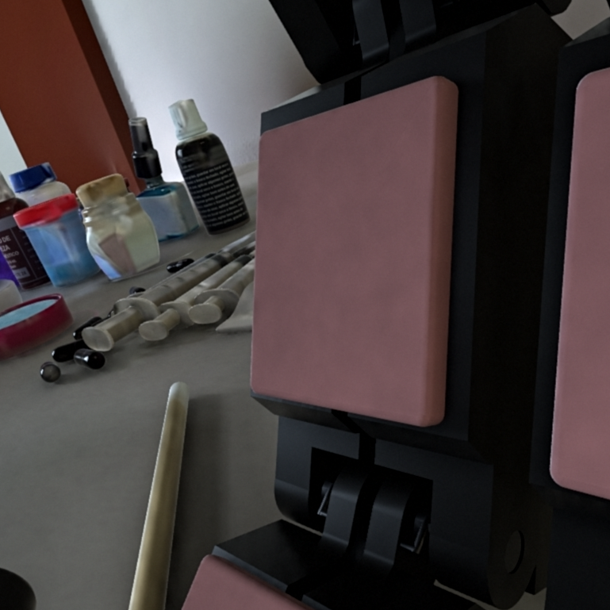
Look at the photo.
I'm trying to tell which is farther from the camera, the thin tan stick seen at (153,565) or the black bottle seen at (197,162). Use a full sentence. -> Of the thin tan stick seen at (153,565) and the black bottle seen at (197,162), the one sitting further away is the black bottle.
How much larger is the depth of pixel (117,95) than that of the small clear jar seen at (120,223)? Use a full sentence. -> The depth gap between the small clear jar seen at (120,223) and the farther pixel (117,95) is 38.4 inches.
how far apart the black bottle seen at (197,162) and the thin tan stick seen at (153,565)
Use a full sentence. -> In the real scene, the black bottle seen at (197,162) and the thin tan stick seen at (153,565) are separated by 12.9 inches, point to point.
